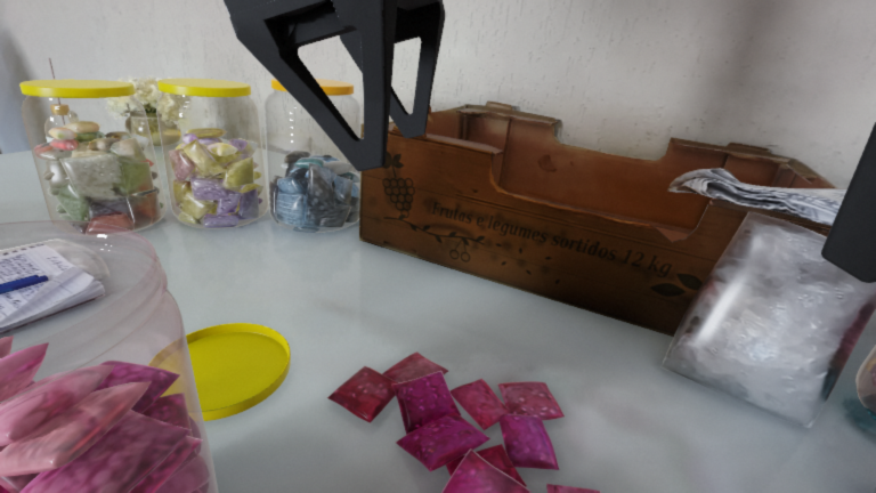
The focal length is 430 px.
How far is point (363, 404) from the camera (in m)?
0.341
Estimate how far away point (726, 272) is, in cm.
39.1
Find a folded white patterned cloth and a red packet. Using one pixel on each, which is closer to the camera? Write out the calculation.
Folded white patterned cloth: pixel (723, 190), depth ≈ 41.0 cm
Red packet: pixel (491, 412), depth ≈ 34.4 cm
Comparison: 34.4 < 41.0
Closer to the camera: red packet
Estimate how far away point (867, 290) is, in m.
0.345
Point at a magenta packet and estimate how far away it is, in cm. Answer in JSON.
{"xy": [428, 450], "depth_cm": 30.0}
